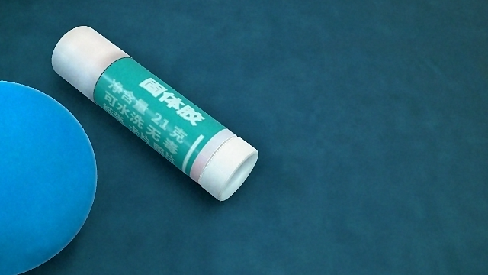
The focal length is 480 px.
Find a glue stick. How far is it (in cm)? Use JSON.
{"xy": [174, 129], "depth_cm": 18.6}
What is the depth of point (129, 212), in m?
0.192
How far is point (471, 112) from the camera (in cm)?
23.6
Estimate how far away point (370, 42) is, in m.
0.254
